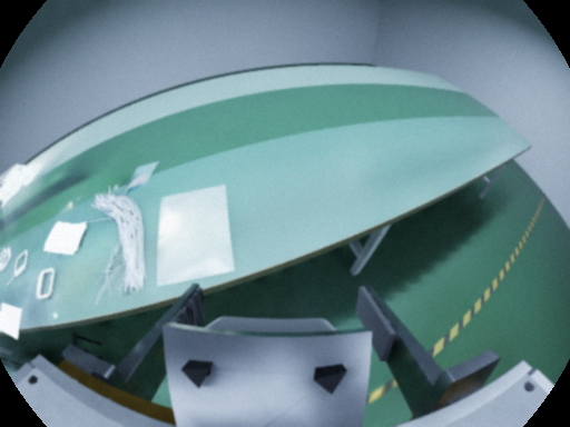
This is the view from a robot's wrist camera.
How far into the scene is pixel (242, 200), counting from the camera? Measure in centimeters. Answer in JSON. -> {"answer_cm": 51.5}
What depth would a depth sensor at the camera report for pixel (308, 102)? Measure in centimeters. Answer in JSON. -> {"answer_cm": 86.8}
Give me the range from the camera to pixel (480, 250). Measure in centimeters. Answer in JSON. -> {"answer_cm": 124.5}
